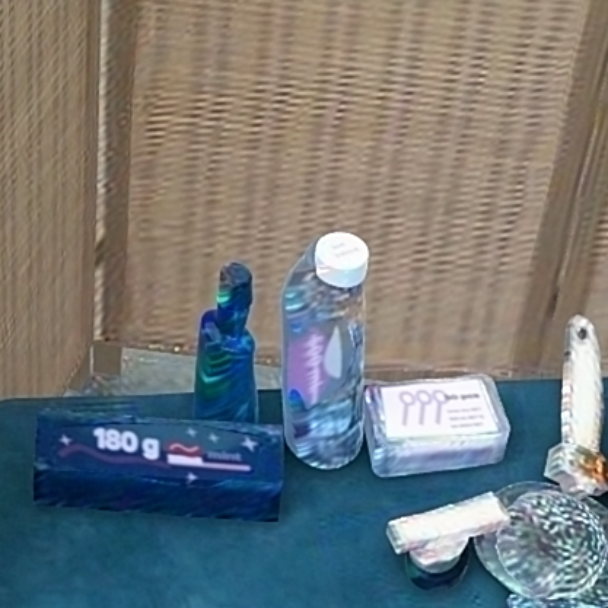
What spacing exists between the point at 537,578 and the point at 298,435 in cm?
18.4

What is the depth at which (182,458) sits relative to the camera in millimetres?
1382

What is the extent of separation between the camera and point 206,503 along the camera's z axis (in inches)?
54.67

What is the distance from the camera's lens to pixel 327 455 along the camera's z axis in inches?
55.91

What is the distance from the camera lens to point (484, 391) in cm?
145.4

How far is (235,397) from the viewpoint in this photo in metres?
1.408

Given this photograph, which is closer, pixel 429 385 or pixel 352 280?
pixel 352 280

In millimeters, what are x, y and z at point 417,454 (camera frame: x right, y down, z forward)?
(75, 99, 1423)

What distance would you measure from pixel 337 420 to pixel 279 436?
0.129ft

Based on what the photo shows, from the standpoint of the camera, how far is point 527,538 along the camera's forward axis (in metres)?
1.363

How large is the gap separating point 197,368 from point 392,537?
0.180 m

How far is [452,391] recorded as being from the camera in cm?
145.2

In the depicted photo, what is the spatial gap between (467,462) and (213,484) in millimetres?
179

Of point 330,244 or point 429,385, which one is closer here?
point 330,244

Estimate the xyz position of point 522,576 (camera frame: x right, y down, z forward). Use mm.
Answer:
(138, 172, 1360)

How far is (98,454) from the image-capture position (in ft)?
4.527
